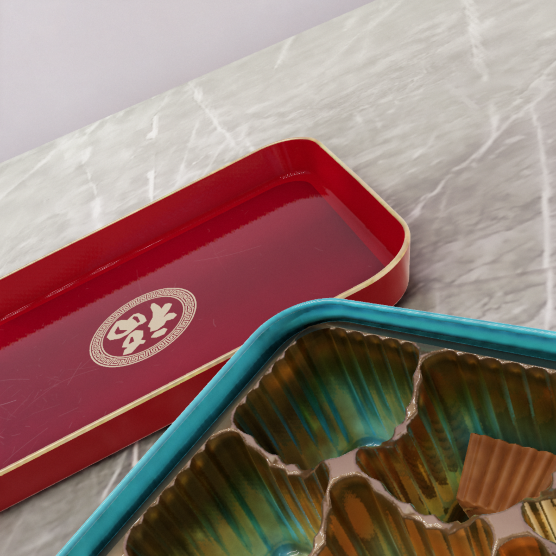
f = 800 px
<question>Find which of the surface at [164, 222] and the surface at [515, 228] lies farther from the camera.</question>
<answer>surface at [164, 222]</answer>
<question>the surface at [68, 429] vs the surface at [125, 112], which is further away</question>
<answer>surface at [125, 112]</answer>
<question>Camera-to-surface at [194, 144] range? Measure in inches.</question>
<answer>21.6</answer>
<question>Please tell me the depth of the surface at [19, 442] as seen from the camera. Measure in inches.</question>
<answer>13.2</answer>
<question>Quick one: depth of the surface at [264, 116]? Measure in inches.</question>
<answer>21.3</answer>
